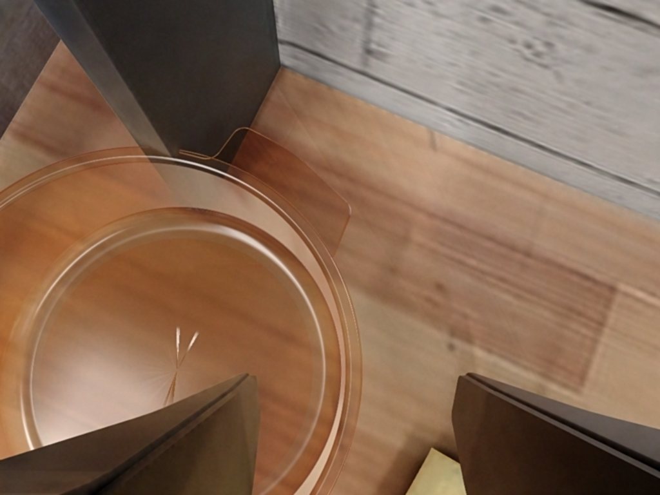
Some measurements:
<question>Estimate the camera's range to the spot at pixel x=26, y=160. Answer in centimeters. Just the number.</question>
<answer>16.1</answer>
<question>How far is the spot at pixel x=580, y=220 from me, looking through this camera in centimeters? Just the number.</question>
<answer>15.9</answer>
<question>How far does the camera sit from the spot at pixel x=575, y=216 in centimeters? Just the number.</question>
<answer>15.9</answer>
<question>Depth reading at the spot at pixel x=467, y=419 in centimeters? Just the number.</question>
<answer>9.7</answer>
<question>I'd like the distance from the camera to the spot at pixel x=257, y=408. Answer in centimeters. Just the number.</question>
<answer>10.5</answer>
<question>Please give distance of the spot at pixel x=580, y=220 from the spot at pixel x=454, y=315. Answer in centimeters. Just the number.</question>
<answer>4.2</answer>
<question>How far back from the lens is the spot at pixel x=454, y=315 in centimeters? Just the number.</question>
<answer>15.3</answer>
<question>Looking at this photo, what's the depth of the spot at pixel x=373, y=308 in centimeters? Just the number.</question>
<answer>15.4</answer>
